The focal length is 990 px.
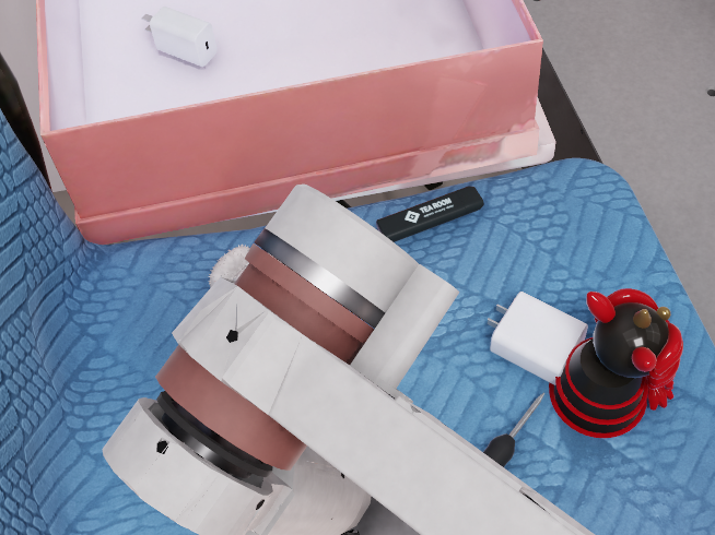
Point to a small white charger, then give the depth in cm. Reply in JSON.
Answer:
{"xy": [180, 28], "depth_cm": 79.8}

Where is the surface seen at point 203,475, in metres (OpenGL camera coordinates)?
(-0.039, -0.053, -0.265)

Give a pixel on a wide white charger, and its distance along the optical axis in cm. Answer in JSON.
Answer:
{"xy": [541, 336], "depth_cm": 64.8}

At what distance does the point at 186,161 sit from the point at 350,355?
435 millimetres

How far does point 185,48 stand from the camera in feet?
2.654

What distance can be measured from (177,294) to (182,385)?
0.449 m

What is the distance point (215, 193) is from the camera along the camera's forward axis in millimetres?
720

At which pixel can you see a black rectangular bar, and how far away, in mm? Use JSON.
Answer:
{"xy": [390, 227], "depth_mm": 720}

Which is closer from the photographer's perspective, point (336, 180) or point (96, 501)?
point (96, 501)

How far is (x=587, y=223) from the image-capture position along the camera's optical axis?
72.9cm

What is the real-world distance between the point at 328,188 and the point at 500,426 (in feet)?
0.716

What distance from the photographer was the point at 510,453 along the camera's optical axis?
620mm

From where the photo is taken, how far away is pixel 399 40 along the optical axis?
83.7 centimetres

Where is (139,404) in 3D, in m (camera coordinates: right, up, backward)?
(-0.059, -0.037, -0.280)

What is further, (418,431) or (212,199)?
(212,199)

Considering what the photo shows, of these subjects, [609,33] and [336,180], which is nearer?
[336,180]

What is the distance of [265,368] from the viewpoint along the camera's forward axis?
0.264 metres

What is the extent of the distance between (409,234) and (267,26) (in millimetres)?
257

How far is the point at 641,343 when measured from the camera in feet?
1.930

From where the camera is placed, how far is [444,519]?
0.245 metres
